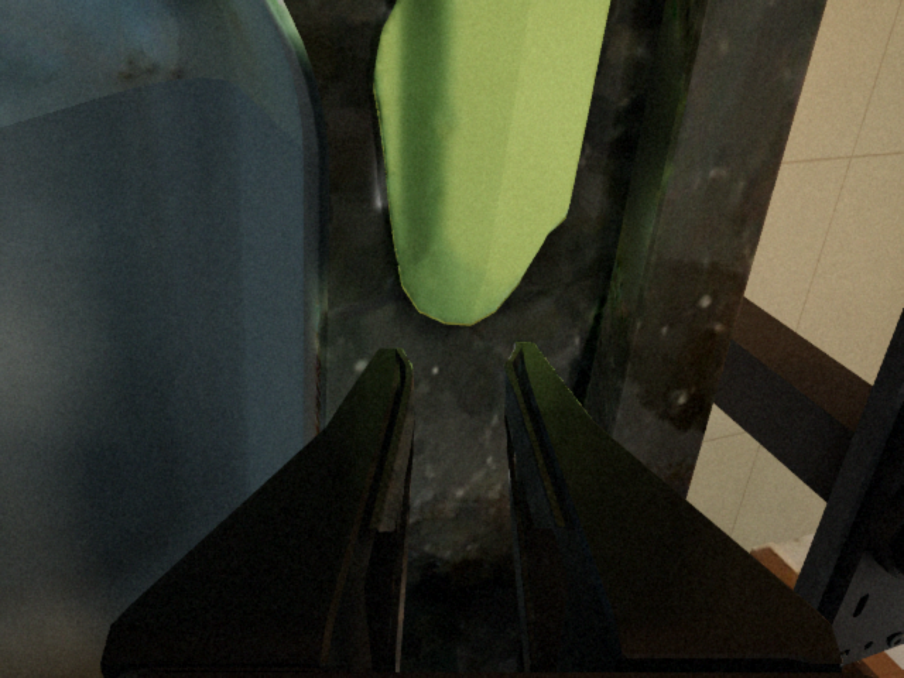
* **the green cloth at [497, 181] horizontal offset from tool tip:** right 11 mm
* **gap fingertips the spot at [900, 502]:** 293 mm
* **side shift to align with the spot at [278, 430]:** left 71 mm
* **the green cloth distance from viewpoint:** 247 mm
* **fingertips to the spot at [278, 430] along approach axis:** 131 mm
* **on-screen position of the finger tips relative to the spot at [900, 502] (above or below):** above
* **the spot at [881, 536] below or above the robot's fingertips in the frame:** below
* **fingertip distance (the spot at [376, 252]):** 113 mm
